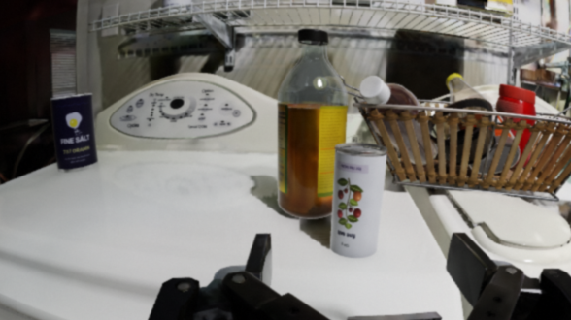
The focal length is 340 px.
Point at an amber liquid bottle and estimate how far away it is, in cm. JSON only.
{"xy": [304, 180], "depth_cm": 32.3}
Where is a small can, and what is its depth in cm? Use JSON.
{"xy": [360, 232], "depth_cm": 25.8}
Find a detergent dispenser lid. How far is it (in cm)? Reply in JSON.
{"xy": [530, 234], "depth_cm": 27.4}
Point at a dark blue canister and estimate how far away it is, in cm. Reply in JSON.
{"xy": [82, 151], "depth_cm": 50.3}
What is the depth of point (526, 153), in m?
0.341
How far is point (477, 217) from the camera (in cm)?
31.6
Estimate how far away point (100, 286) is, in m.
0.237
